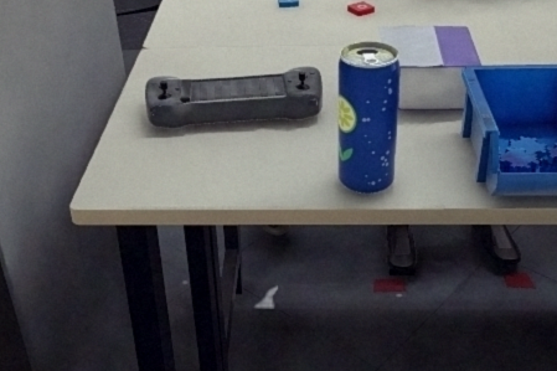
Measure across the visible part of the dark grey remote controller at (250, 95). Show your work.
Real span ≈ 20.7 cm
Edge pixels: (145, 103), (322, 91)
Span in the image = √((322 − 145)² + (103 − 91)²) = 177 px
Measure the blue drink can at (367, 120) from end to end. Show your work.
Real span ≈ 15.0 cm
Edge pixels: (366, 193), (369, 42)
Span in the image = √((369 − 366)² + (193 − 42)²) = 151 px
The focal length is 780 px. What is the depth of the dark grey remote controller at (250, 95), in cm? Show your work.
Depth = focal length × real span / span in the image = 780 × 20.7 / 177 = 91.2 cm
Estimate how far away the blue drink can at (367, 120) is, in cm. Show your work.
Depth = focal length × real span / span in the image = 780 × 15.0 / 151 = 77.5 cm
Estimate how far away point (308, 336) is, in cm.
166.4
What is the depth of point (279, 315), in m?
1.724
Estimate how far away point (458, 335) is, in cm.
164.9
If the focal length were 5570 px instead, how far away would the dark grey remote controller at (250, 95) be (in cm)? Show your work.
Depth = focal length × real span / span in the image = 5570 × 20.7 / 177 = 651.4 cm
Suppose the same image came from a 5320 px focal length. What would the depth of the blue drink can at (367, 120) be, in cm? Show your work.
Depth = focal length × real span / span in the image = 5320 × 15.0 / 151 = 528.5 cm
